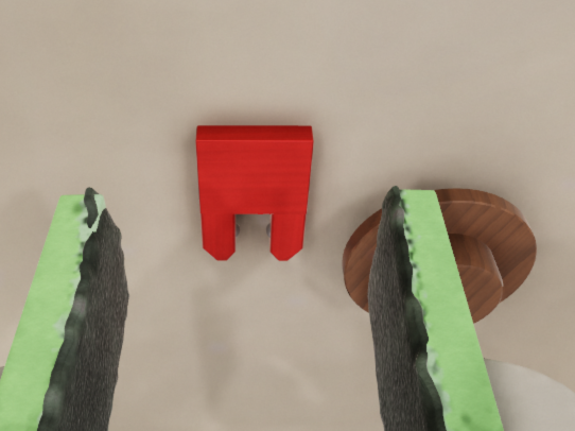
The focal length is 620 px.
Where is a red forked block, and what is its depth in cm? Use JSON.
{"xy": [229, 169], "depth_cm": 12.0}
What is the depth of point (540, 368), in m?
0.178
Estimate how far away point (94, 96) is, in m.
0.115
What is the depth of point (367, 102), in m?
0.116
